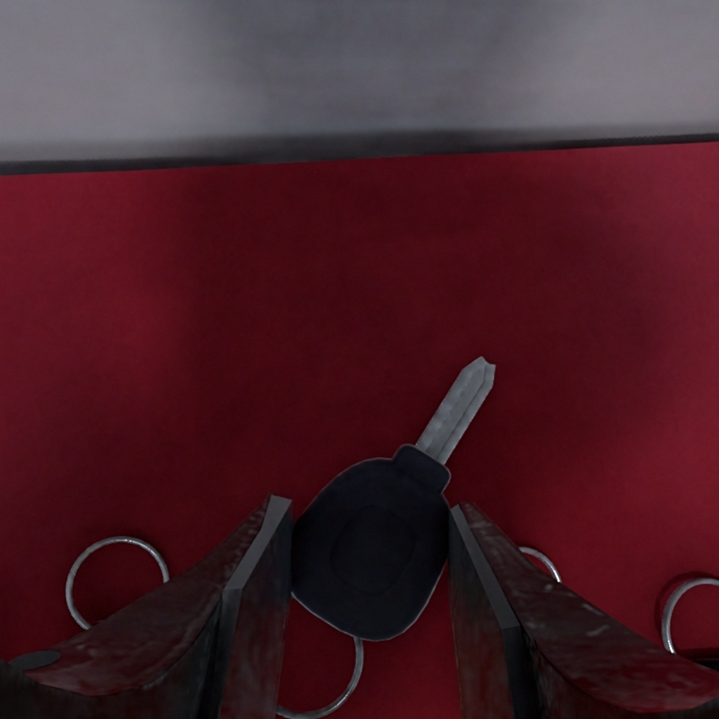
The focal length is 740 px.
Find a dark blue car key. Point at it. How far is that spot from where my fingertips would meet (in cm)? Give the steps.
Where the fingertips would meet: at (367, 494), depth ≈ 14.3 cm
Dark blue car key: at (373, 510), depth ≈ 14.5 cm
Forward = object depth - fingertip depth = 14.5 - 14.3 = 0.2 cm
Right of the fingertips ≈ 0.1 cm
Down from the fingertips ≈ 0.3 cm
Total distance = sqrt(forward^2 + right^2 + down^2) = sqrt(0.2^2 + 0.1^2 + 0.3^2) = 0.4 cm
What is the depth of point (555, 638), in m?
0.082
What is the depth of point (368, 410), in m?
0.190
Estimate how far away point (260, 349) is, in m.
0.190
